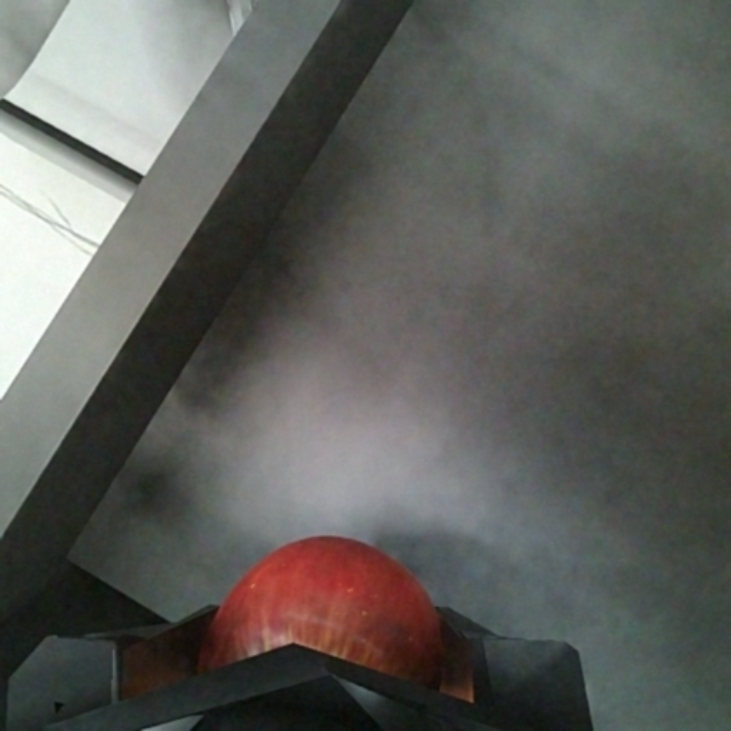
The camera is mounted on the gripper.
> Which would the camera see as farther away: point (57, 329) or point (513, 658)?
Point (57, 329)
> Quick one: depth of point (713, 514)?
Roughly 9.2 in
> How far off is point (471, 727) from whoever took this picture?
Roughly 3.4 in
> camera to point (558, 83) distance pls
Roughly 9.5 in
